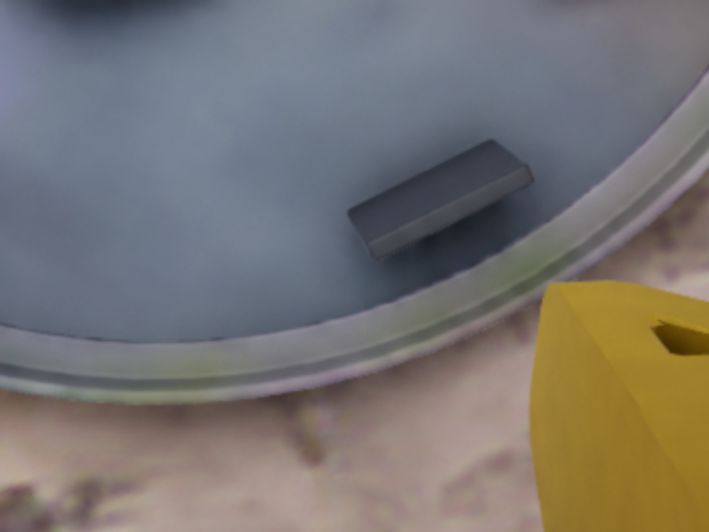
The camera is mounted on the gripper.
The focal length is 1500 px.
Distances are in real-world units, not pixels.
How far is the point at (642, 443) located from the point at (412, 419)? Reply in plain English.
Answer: The actual distance between the point at (642, 443) and the point at (412, 419) is close to 17.0 cm.
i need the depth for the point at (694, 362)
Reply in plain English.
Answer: The distance from the camera to the point at (694, 362) is 8.2 cm.
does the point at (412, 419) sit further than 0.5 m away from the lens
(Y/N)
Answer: N
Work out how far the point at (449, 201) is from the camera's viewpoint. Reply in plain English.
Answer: The point at (449, 201) has a depth from the camera of 20.1 cm.
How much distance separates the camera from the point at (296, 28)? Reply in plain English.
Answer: Measured from the camera, the point at (296, 28) is 22.0 cm away.
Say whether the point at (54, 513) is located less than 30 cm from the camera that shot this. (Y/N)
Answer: Y
